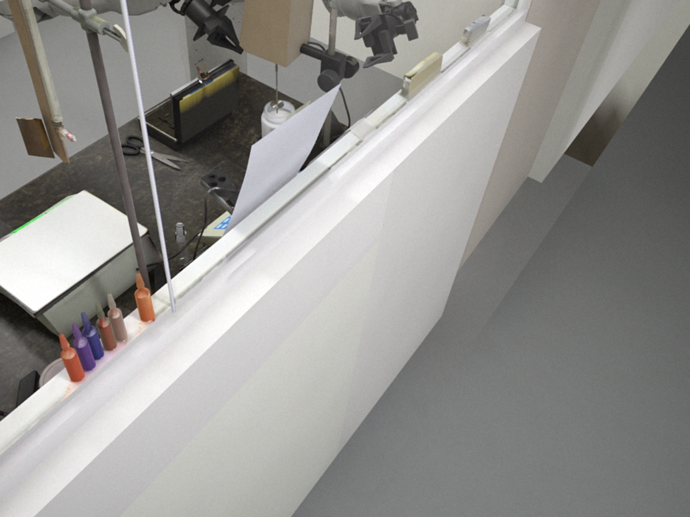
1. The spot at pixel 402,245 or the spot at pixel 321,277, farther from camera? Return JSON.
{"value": "spot at pixel 402,245"}
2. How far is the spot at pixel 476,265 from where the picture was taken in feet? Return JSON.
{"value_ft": 8.8}
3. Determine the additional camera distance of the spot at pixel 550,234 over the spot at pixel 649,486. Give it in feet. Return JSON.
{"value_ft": 2.4}
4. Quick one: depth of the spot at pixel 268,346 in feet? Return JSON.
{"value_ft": 3.5}
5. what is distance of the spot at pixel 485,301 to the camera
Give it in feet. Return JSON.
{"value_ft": 8.4}
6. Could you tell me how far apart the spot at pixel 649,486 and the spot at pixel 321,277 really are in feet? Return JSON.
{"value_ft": 5.3}
